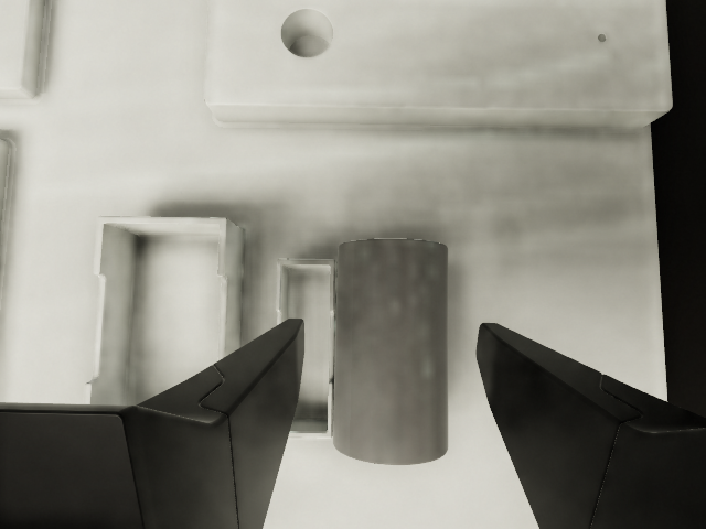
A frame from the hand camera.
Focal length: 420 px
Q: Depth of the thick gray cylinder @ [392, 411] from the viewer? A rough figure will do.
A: 11 centimetres.
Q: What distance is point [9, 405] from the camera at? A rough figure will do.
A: 4 centimetres.
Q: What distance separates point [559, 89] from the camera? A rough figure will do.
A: 13 centimetres.
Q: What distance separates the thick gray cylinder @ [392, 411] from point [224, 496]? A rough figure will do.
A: 5 centimetres.
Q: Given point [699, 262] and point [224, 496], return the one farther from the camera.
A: Point [699, 262].
